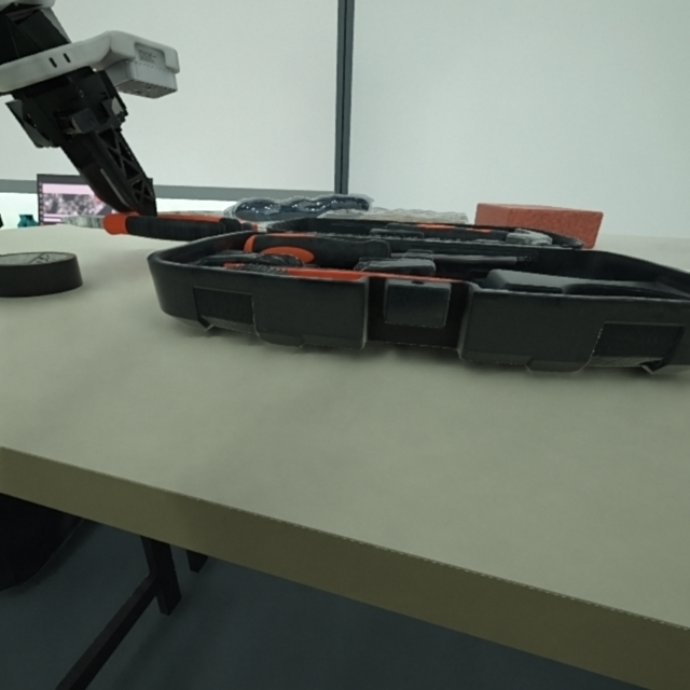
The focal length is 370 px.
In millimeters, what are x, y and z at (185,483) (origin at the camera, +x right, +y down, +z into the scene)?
(-36, 31, 83)

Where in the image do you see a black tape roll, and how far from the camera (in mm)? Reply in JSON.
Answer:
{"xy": [45, 274], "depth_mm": 208}

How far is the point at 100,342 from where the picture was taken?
15.4 cm

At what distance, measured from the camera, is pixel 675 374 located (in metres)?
0.143

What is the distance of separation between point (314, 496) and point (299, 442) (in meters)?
0.019

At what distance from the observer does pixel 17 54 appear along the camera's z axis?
219 mm

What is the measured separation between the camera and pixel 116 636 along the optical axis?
0.634 meters

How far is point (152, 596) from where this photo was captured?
71.0 centimetres

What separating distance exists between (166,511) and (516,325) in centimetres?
11.8

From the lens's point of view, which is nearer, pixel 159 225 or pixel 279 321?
pixel 279 321

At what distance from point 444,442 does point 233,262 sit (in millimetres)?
146

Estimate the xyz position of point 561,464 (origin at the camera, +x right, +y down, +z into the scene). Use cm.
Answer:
(5.5, 3.0, 9.3)

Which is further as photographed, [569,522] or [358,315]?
[358,315]

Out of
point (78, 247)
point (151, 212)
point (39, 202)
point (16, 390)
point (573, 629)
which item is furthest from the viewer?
point (39, 202)

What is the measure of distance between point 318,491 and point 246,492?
0.63 inches

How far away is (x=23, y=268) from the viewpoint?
0.201m

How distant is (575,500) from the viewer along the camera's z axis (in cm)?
8.2

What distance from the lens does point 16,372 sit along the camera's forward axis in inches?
5.02
